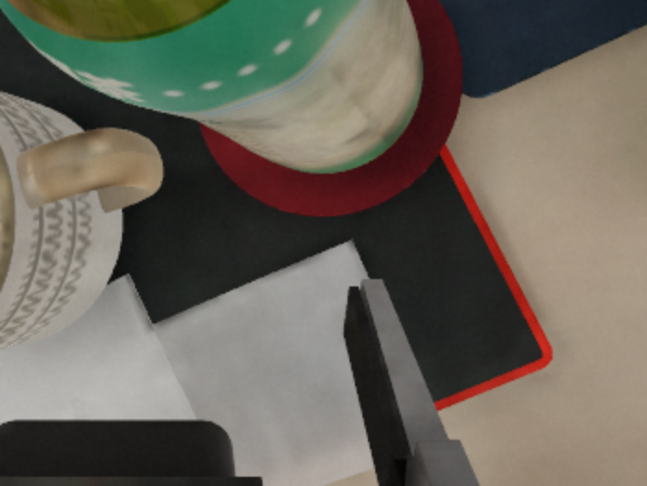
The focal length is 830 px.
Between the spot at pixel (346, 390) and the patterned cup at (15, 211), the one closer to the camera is the patterned cup at (15, 211).
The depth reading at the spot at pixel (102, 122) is 28.2 centimeters.
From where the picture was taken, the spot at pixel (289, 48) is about 11.5 centimeters away.
